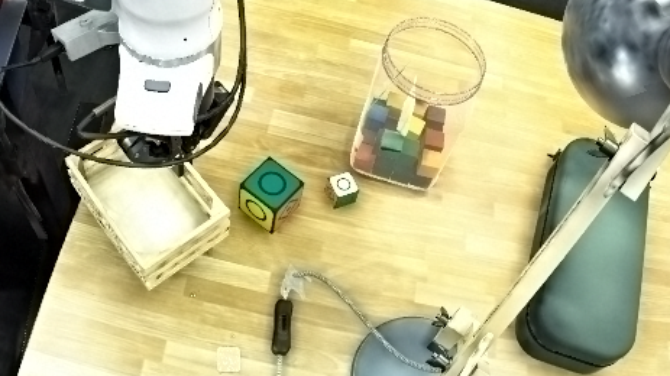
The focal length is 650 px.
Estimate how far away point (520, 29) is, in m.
1.08
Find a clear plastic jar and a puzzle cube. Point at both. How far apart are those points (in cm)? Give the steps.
Clear plastic jar: pixel (430, 99), depth ≈ 68.7 cm
Puzzle cube: pixel (278, 195), depth ≈ 71.3 cm
Gap in the image plane ≈ 20.0 cm
Depth gap = 71.3 − 68.7 = 2.6 cm
Total distance = √(gap in the image plane² + depth gap²) = √(20.0² + 2.6²) = 20.2 cm
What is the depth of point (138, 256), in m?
0.58
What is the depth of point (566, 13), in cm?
48.4
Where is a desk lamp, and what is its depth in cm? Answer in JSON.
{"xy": [622, 36], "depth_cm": 41.6}
